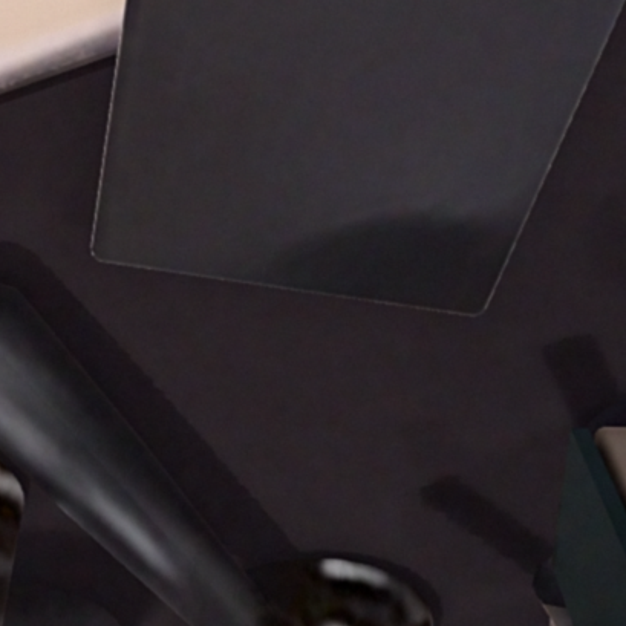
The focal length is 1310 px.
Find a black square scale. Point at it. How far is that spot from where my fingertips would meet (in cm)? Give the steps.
Where the fingertips would meet: at (162, 496), depth ≈ 15.5 cm
Black square scale: at (363, 60), depth ≈ 24.0 cm
Forward = object depth - fingertip depth = 24.0 - 15.5 = 8.5 cm
Right of the fingertips ≈ 3.5 cm
Down from the fingertips ≈ -5.8 cm
Straight-line distance = √(forward² + right² + down²) = √(8.5² + 3.5² + (-5.8)²) = 10.9 cm
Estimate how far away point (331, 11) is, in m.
0.233
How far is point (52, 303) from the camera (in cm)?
31.7
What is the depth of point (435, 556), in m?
0.380
